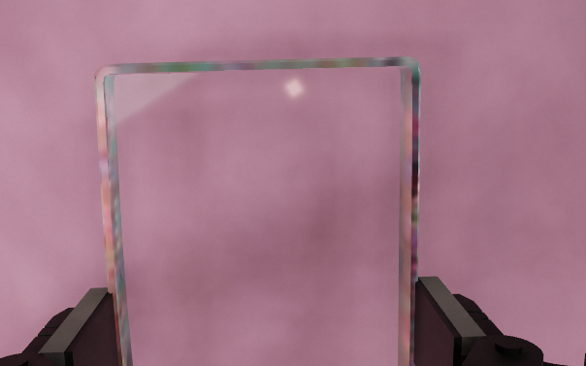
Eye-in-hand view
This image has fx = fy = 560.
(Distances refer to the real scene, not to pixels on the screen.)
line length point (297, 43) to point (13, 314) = 0.12 meters
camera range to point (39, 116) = 0.16 meters
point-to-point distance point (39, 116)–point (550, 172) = 0.15 meters
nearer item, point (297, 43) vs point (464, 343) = Point (464, 343)
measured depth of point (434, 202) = 0.17 meters
